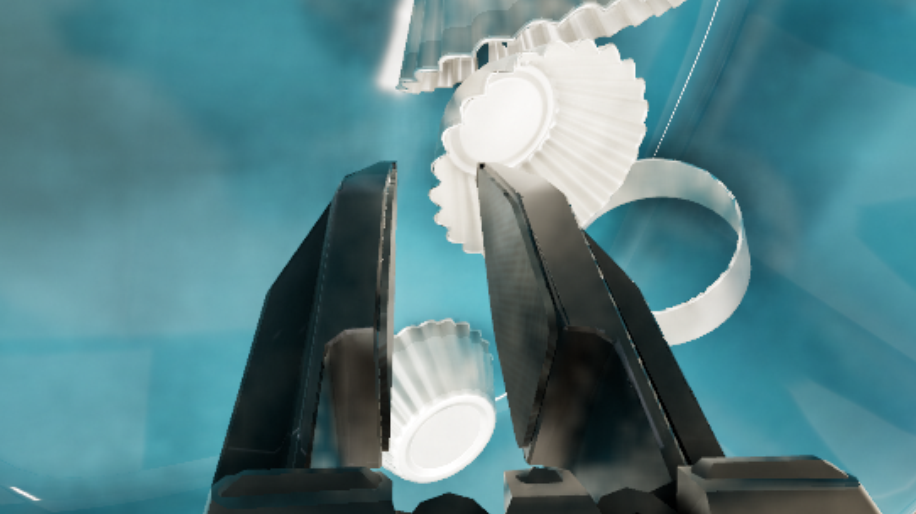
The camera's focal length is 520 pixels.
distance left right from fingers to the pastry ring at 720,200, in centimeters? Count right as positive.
7.5
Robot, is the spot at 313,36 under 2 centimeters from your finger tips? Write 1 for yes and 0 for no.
0
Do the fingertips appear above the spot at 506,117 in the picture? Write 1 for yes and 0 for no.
0
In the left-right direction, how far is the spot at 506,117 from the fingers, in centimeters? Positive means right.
1.8
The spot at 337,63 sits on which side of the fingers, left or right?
left
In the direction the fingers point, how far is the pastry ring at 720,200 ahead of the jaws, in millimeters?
16
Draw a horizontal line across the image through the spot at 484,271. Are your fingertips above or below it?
above
